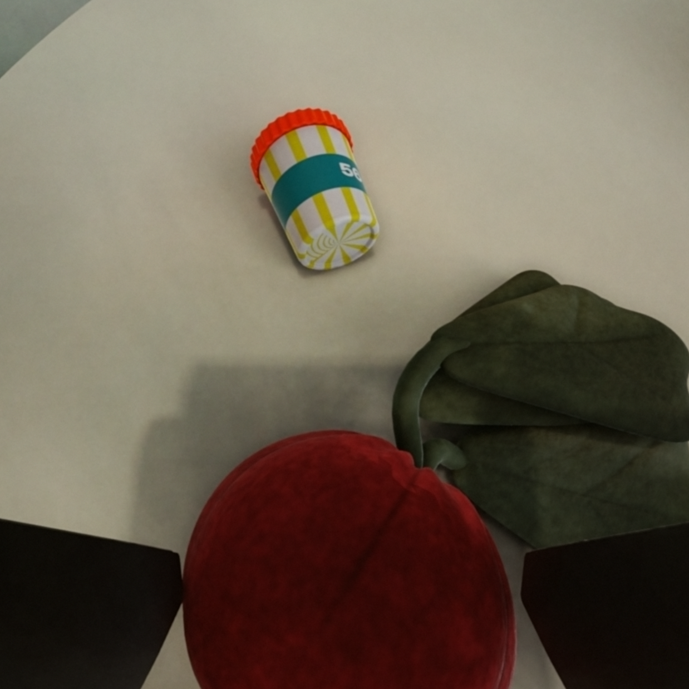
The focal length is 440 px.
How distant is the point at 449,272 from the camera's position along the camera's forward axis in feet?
0.62

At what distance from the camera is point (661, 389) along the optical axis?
12.8 cm

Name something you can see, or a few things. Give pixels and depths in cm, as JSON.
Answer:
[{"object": "red plush toy", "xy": [598, 439], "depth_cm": 14.1}, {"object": "striped cup", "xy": [320, 212], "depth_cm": 16.0}]

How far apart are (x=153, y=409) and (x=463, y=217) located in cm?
15.4

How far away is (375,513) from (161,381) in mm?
117

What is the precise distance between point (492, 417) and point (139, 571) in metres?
0.11

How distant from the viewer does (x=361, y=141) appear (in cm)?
22.3

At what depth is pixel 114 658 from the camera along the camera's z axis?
0.07 m

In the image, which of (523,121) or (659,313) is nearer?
(659,313)

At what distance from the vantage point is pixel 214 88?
0.790 ft

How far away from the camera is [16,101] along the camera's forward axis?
0.777ft

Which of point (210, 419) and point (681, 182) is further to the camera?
point (681, 182)

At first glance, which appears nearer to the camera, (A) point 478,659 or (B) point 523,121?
(A) point 478,659

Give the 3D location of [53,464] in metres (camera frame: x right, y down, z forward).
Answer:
(-0.102, 0.042, 0.156)

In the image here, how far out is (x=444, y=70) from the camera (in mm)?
246

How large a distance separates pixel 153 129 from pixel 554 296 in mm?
208

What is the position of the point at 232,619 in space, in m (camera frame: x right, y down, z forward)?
(-0.019, 0.046, 0.075)

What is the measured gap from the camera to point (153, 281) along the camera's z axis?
188mm
